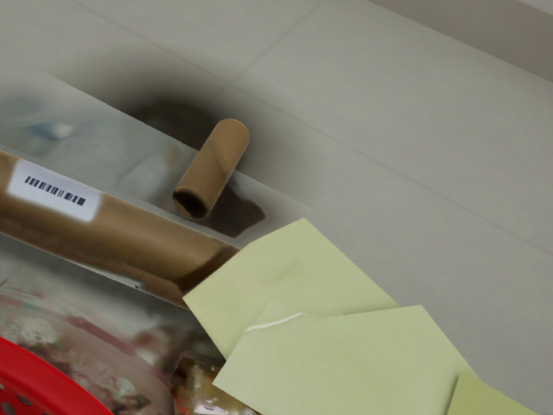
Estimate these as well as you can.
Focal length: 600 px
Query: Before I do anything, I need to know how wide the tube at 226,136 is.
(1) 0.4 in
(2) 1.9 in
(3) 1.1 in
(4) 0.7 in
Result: 2
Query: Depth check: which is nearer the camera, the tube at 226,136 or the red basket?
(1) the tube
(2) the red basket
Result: 2
